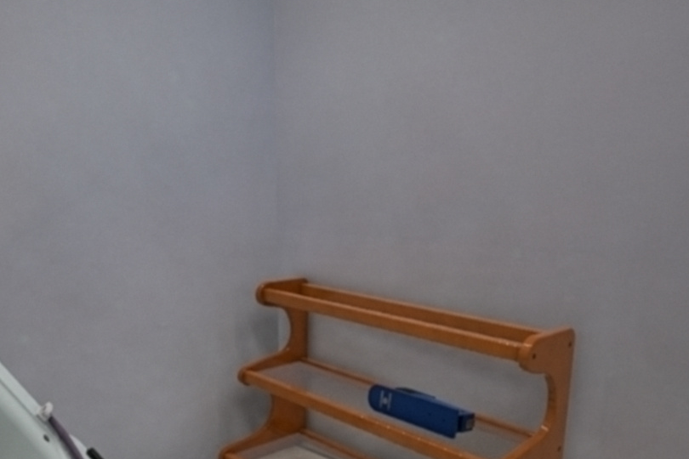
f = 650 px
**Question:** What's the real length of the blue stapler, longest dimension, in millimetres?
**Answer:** It comes to about 153 mm.

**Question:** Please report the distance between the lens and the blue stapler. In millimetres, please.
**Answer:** Somewhere near 874 mm.

